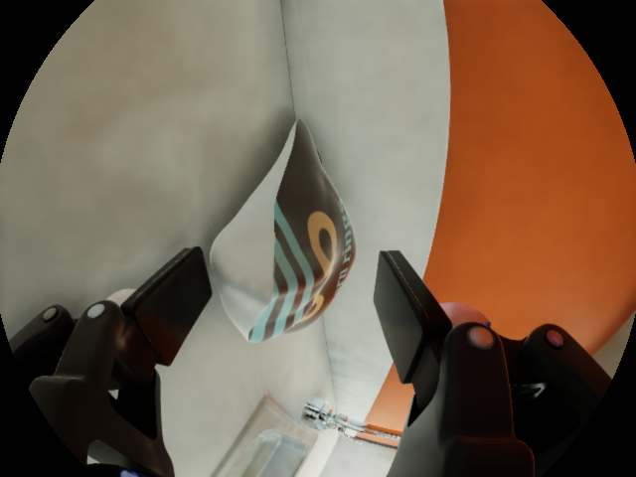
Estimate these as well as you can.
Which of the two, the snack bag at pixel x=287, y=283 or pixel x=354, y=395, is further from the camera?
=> pixel x=354, y=395
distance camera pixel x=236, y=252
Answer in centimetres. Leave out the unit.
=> 7.0
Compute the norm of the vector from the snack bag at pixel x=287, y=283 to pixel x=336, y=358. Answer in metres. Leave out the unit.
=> 0.338
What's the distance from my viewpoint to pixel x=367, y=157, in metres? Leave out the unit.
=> 0.142
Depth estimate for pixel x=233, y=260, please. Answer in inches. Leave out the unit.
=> 2.6
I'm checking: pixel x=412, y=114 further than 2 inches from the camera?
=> yes
